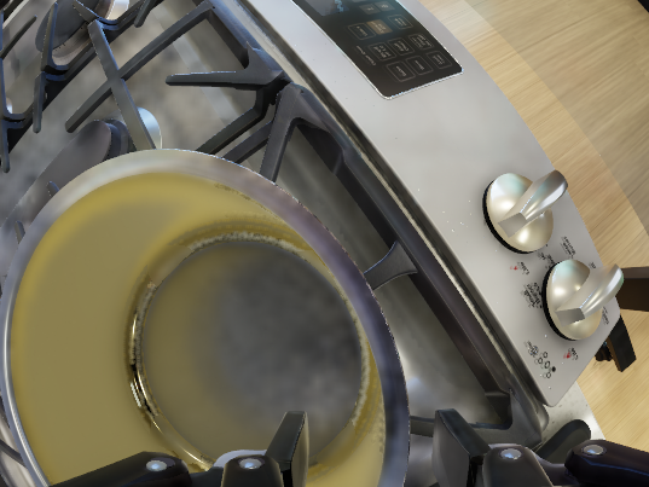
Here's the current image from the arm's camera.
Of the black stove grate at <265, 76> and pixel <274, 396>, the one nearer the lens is pixel <274, 396>.
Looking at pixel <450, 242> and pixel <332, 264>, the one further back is pixel <450, 242>.
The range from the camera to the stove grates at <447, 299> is 19.0 cm.
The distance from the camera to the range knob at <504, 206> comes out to 20.1 cm.
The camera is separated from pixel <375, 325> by 9.1 cm.
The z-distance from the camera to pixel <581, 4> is 113.0 cm.
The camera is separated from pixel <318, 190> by 26.8 cm.
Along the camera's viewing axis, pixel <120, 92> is 24.1 cm out.
